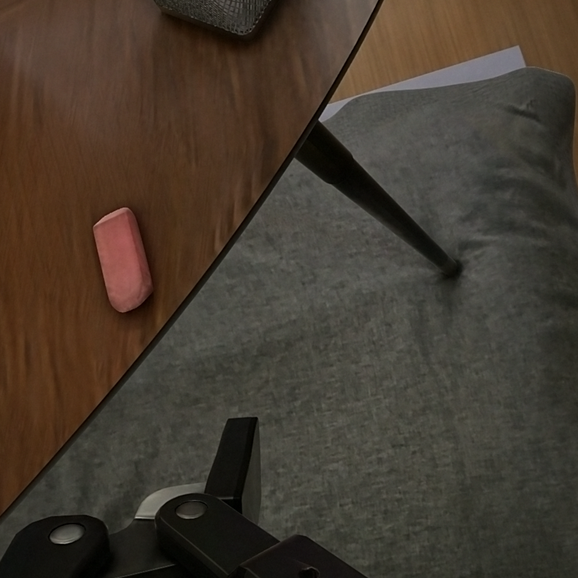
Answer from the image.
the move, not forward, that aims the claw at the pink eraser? left: 13.0 cm / up: 1.8 cm
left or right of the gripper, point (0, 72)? left
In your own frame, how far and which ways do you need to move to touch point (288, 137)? left: 4.3 cm / up: 7.4 cm / forward: 19.7 cm
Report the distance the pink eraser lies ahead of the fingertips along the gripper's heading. about 17.9 cm
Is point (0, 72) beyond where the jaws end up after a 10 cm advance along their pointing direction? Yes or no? yes
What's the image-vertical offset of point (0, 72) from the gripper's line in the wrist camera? up: 11.2 cm
